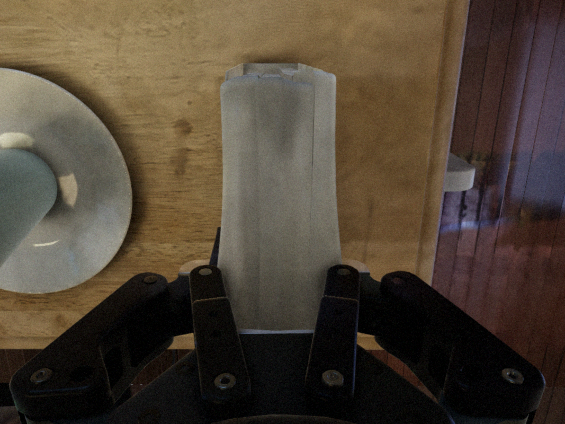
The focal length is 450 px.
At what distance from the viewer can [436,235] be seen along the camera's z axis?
0.37 m

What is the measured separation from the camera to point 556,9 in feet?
3.81

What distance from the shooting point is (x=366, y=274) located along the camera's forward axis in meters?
0.17

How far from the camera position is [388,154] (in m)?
0.34

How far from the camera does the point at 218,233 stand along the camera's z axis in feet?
0.63

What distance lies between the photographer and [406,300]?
0.484 ft

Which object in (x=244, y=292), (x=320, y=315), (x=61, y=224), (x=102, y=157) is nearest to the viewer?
(x=320, y=315)

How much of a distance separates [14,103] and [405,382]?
320mm

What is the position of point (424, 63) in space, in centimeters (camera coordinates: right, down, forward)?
(10.0, -10.4, 32.1)

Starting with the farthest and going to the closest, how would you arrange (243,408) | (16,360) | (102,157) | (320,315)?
(16,360) > (102,157) > (320,315) > (243,408)

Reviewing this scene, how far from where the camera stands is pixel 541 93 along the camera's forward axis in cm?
122.8

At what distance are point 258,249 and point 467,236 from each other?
4.349 feet

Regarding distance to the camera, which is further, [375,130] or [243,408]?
[375,130]

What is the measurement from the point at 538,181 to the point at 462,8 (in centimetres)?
116.8

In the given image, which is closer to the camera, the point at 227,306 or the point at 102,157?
the point at 227,306

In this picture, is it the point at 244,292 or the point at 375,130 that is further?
the point at 375,130

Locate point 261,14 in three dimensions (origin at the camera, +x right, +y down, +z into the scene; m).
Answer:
(-0.015, -0.135, 0.306)

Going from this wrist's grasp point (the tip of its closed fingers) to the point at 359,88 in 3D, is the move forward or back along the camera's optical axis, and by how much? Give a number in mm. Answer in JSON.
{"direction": "forward", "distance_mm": 117}

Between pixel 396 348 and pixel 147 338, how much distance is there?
88 mm

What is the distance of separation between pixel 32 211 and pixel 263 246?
0.20m

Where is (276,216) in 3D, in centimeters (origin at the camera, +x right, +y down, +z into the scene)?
(-0.2, 0.2, 15.4)

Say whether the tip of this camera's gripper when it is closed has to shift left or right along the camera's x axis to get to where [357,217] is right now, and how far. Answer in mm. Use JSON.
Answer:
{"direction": "right", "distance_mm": 64}

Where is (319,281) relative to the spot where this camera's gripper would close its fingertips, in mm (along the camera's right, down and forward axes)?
(18, 10, -43)

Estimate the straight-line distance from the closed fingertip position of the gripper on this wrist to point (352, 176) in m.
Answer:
0.16

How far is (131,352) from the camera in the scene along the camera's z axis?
152mm

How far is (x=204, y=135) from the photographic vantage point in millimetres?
333

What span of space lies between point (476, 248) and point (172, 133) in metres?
1.25
